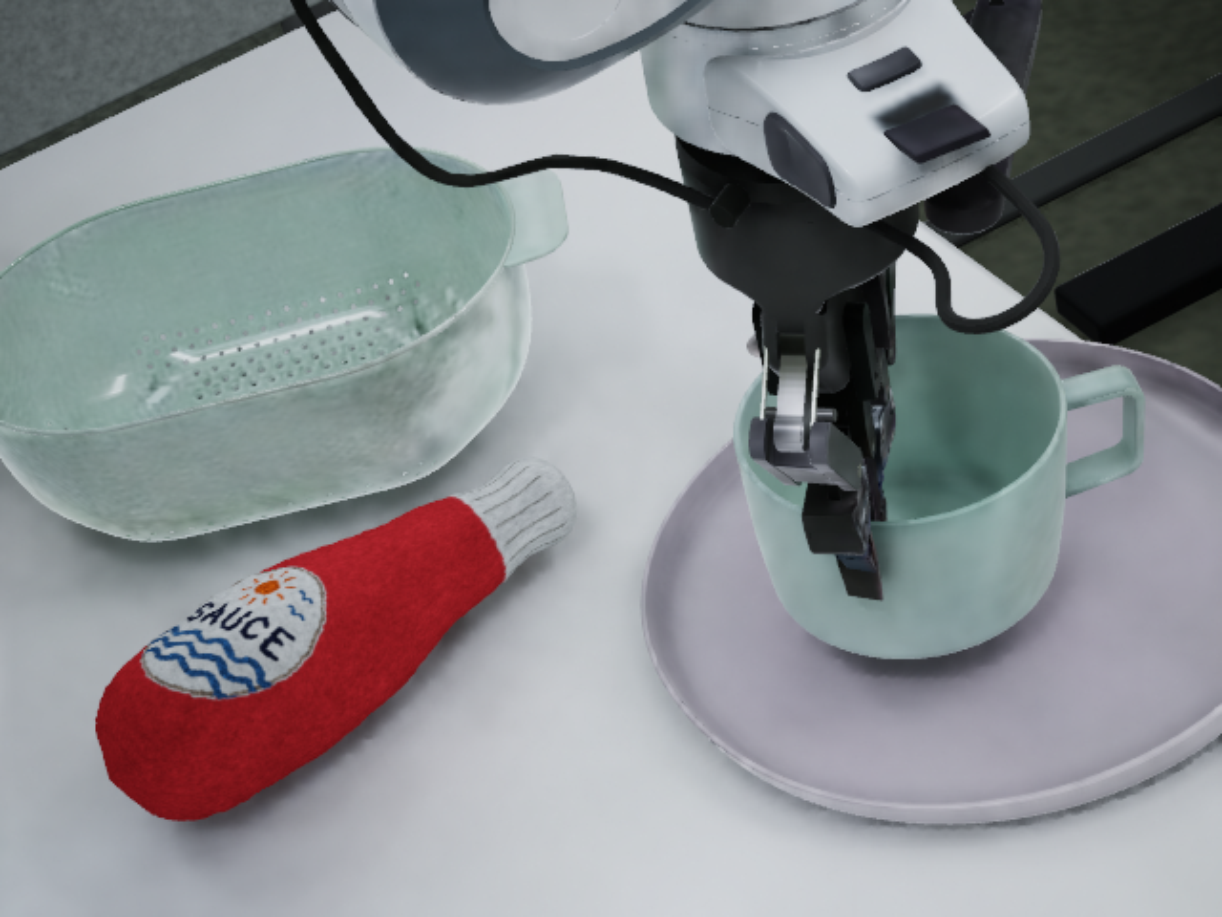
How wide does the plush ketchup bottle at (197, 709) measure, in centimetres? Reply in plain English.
Probably around 7.0 cm.

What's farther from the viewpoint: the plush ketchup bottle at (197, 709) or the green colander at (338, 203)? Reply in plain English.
The green colander, I'd say.

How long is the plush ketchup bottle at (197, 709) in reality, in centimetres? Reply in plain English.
That's around 22.9 cm.

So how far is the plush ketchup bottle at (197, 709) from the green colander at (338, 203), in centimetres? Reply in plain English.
roughly 33.2 cm

